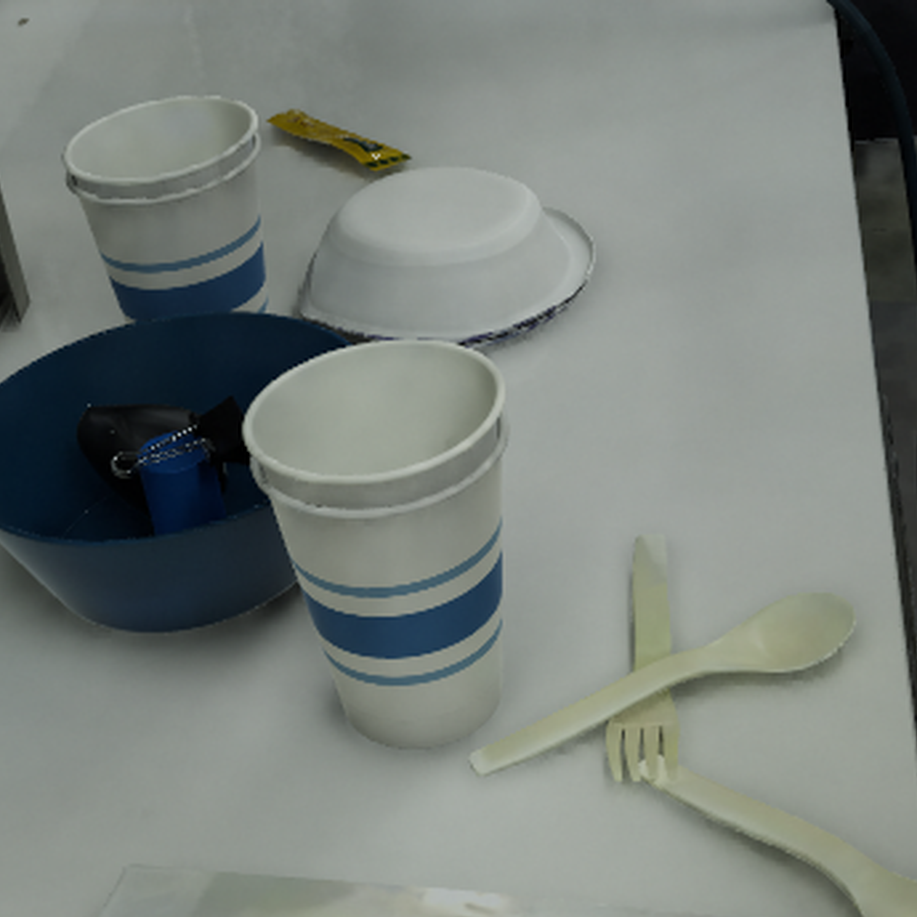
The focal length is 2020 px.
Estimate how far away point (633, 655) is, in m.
0.747
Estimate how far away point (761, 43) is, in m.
1.191
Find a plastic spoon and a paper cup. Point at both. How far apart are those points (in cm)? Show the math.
Plastic spoon: at (827, 620), depth: about 73.4 cm
Paper cup: at (346, 421), depth: about 72.4 cm
Offset in the image plane: about 19.0 cm
Depth offset = 73.4 - 72.4 = 1.0 cm
Distance = sqrt(offset in the image plane^2 + depth offset^2) = sqrt(19.0^2 + 1.0^2) = 19.0 cm
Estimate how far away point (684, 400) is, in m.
0.885
